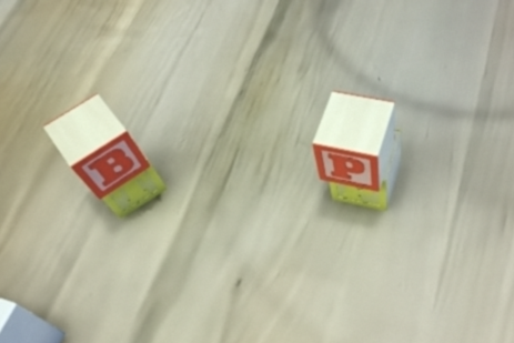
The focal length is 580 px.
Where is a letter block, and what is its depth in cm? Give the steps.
Position in the image: (348, 122)
Edge pixels: (344, 185), (363, 95)
Size in pixels = sqrt((363 - 344)**2 + (185 - 95)**2) = 92 px
Actual size ~ 4.1 cm
Depth = focal length * actual size / size in pixels = 580 * 4.1 / 92 = 25.8 cm
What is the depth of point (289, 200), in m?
0.304
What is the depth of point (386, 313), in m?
0.271
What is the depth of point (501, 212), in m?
0.289
